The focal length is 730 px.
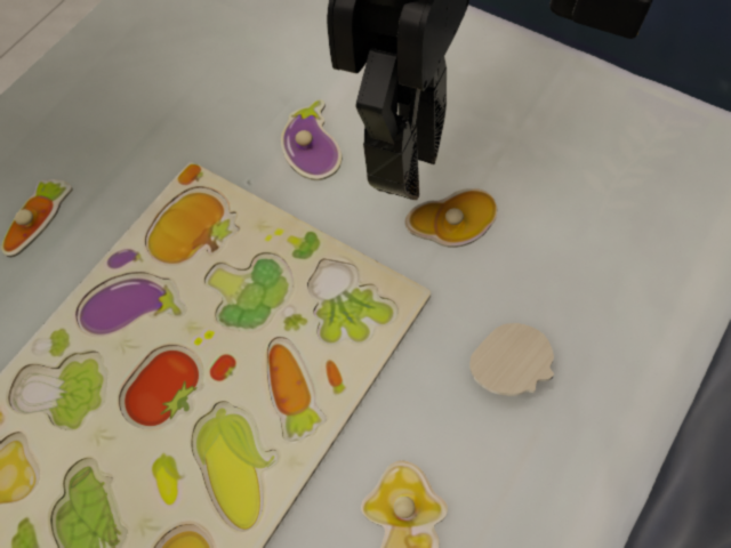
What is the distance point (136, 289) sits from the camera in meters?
0.530

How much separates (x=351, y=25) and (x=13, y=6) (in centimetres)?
169.6

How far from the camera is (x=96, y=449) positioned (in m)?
0.475

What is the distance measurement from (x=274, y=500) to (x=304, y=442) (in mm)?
40

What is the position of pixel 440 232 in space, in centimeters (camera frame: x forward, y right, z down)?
(53.7, 5.5, -3.1)

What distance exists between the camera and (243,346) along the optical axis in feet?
1.645

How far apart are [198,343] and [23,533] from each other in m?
0.158

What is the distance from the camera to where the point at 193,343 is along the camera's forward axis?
0.505 meters

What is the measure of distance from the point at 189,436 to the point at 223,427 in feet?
0.074

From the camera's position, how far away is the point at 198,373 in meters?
0.497

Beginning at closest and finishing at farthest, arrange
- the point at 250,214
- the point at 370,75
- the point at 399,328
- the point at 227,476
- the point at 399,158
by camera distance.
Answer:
the point at 370,75 → the point at 399,158 → the point at 227,476 → the point at 399,328 → the point at 250,214

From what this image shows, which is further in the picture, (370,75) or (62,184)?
(62,184)

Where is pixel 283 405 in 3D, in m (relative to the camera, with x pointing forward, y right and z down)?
(0.483, -0.054, 0.087)

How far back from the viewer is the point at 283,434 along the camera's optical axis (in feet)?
1.557

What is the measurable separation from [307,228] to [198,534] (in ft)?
0.731

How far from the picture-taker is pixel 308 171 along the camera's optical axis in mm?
568

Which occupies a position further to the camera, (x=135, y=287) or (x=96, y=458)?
(x=135, y=287)

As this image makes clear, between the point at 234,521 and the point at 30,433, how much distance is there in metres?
0.152

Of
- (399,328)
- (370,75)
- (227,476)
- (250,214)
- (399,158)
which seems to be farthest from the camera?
(250,214)

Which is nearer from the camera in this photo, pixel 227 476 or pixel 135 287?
pixel 227 476

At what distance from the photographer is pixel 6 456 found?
479 millimetres

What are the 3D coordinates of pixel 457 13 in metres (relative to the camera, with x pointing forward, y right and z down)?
(0.400, 0.050, -0.143)

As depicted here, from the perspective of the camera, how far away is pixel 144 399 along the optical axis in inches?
19.35
